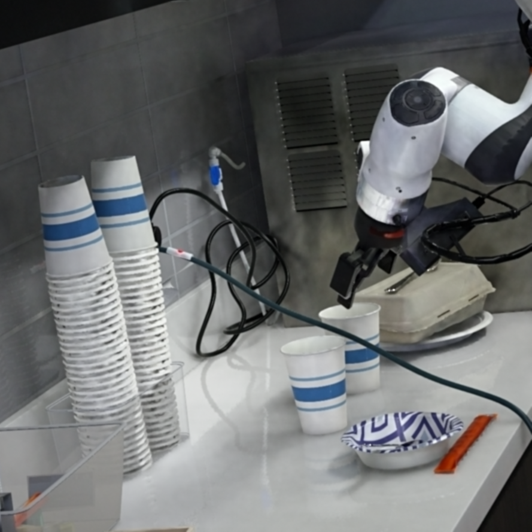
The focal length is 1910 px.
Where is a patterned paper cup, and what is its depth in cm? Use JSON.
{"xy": [318, 398], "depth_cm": 252.8}
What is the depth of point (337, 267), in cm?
246.3
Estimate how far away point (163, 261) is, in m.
2.969
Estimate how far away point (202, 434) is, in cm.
263.0
